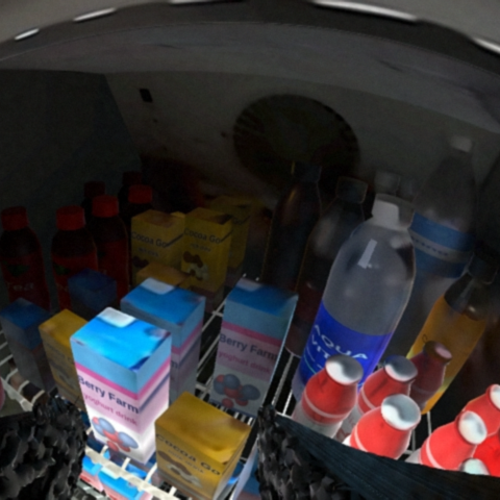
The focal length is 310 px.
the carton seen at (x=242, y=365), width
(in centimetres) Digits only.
4.7

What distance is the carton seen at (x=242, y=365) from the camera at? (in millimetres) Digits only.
230

